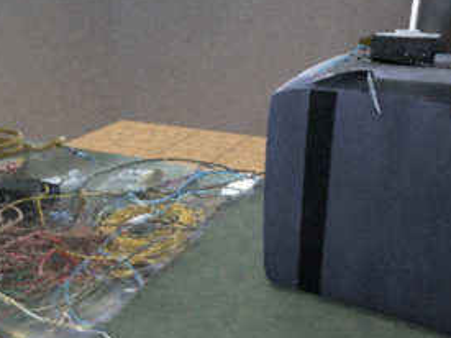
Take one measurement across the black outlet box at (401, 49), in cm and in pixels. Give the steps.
Real span: about 10.2 cm
Opposite edges: (370, 49), (435, 50)
Span in the image = sqrt((435 - 370)^2 + (50 - 49)^2) = 65 px
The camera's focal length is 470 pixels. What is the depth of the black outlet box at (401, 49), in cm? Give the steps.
Depth = focal length * real span / span in the image = 470 * 10.2 / 65 = 73.8 cm
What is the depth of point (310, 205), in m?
0.731
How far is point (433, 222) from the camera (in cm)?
64.8
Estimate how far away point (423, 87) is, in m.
0.627
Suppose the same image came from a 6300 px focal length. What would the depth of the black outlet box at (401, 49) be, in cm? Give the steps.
Depth = focal length * real span / span in the image = 6300 * 10.2 / 65 = 988.6 cm
